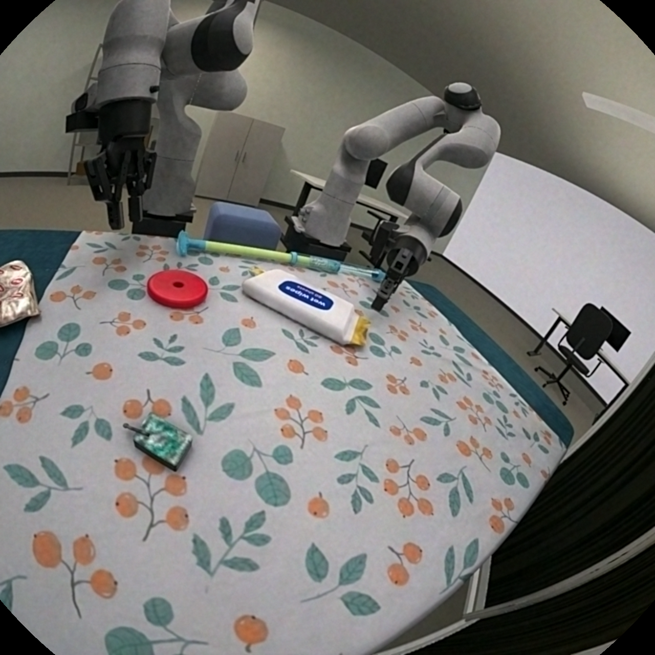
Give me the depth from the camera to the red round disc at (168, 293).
Looking through the camera, the red round disc at (168, 293) is about 0.375 m away.
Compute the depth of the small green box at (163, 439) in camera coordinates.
From the viewpoint of this photo, the small green box at (163, 439) is 0.210 m away.
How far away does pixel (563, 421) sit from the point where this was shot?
The camera sees pixel (563, 421) at a depth of 0.572 m.
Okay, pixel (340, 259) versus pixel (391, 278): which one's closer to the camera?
Measured from the camera, the closer of pixel (340, 259) and pixel (391, 278) is pixel (391, 278).
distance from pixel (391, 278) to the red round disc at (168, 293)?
The real-world distance between pixel (391, 278) and the red round disc at (168, 293) is approximately 0.379 m.
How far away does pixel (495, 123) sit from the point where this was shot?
Pixel (495, 123) lies at roughly 0.561 m from the camera.
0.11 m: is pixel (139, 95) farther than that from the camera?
yes
